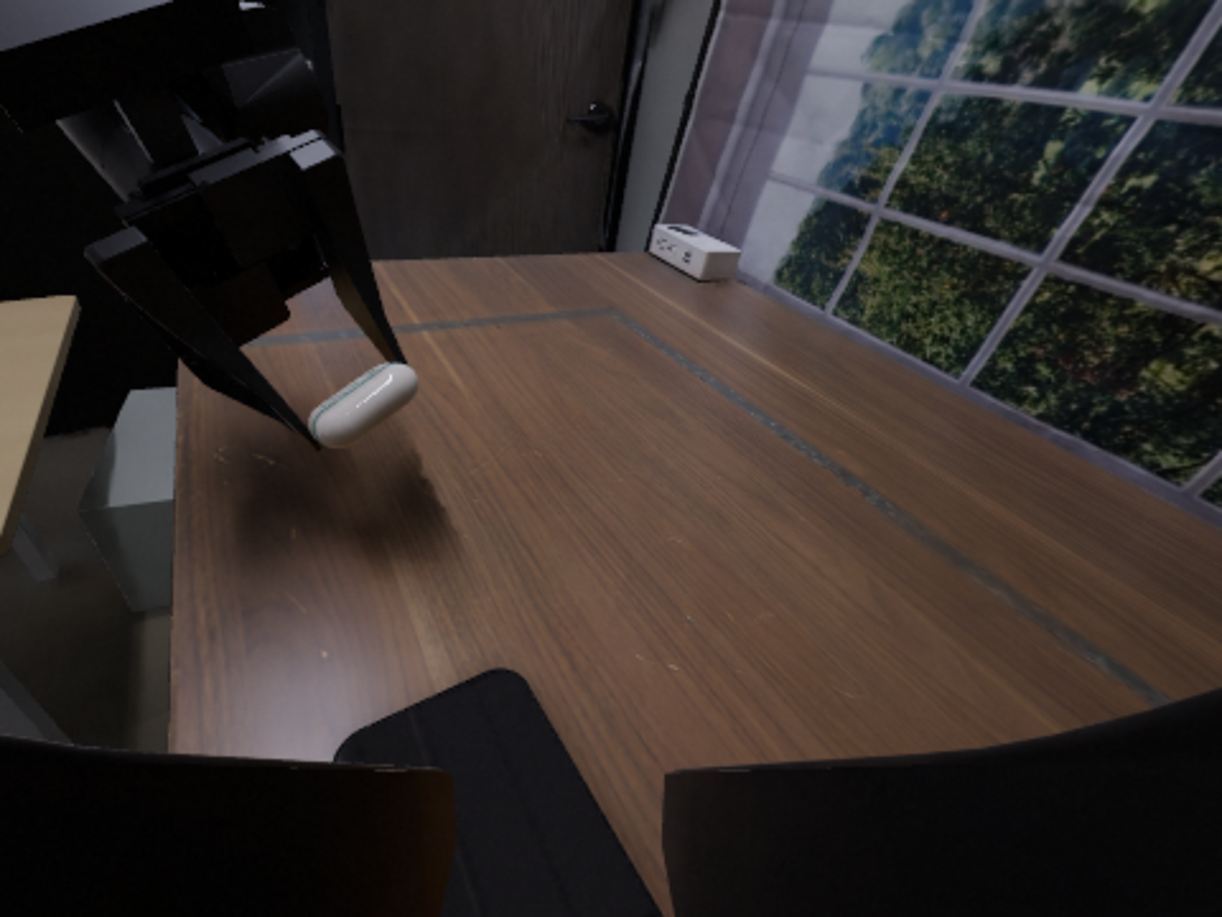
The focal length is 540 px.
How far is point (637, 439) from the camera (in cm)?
46.0
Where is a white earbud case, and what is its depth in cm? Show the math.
Pixel: (342, 419)
Endpoints: (316, 439), (411, 371)
Size in the image = √((411 - 316)² + (439 - 371)²) = 117 px
Real size ≈ 5.8 cm
Depth = focal length × real size / size in the image = 540 × 5.8 / 117 = 26.8 cm
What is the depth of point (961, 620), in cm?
34.0
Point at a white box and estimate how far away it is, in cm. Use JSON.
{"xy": [698, 255], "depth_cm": 80.8}
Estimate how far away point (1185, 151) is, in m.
0.448
